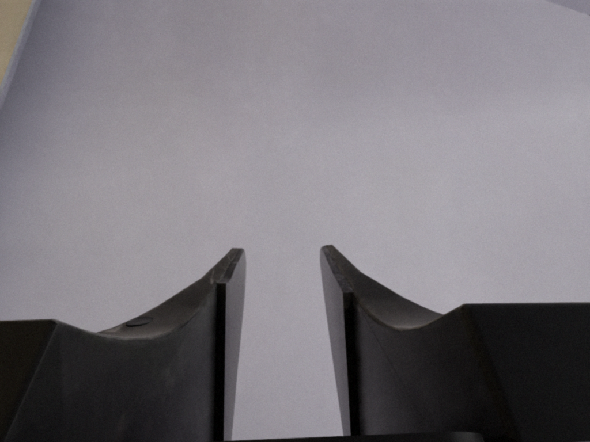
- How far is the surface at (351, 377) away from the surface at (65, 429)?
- The estimated distance from the surface at (65, 429) to the surface at (351, 377) is 74 mm.
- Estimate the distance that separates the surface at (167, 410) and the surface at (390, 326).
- The surface at (167, 410) and the surface at (390, 326) sit about 44 mm from each other.
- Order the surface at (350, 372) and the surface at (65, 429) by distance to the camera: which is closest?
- The nearer to the camera, of the surface at (350, 372) and the surface at (65, 429), is the surface at (65, 429).
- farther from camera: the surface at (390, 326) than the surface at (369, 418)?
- No.
